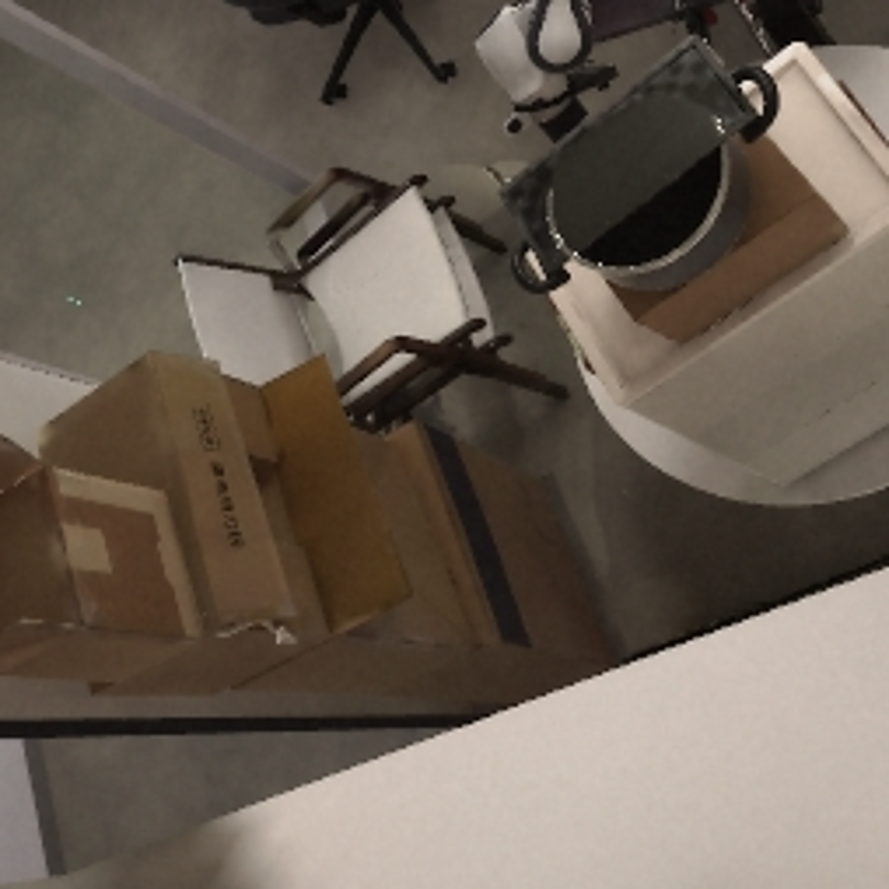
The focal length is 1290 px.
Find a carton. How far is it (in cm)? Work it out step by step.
Pixel: (85, 603)
Edges: (27, 452), (63, 678)
Apparent span = √((63 - 27)² + (678 - 452)²) = 229 px
Physical span ≈ 37.0 cm
Depth = focal length × physical span / apparent span = 1290 × 37.0 / 229 = 208.4 cm
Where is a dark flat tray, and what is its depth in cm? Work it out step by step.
Pixel: (673, 117)
Edges: (523, 234), (727, 73)
Apparent span = √((727 - 523)² + (234 - 73)²) = 260 px
Physical span ≈ 30.0 cm
Depth = focal length × physical span / apparent span = 1290 × 30.0 / 260 = 148.8 cm
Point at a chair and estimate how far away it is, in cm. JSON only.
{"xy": [407, 267], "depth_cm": 329.0}
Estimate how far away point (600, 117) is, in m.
1.612
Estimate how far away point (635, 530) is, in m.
3.400
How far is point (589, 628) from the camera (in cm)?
331.9
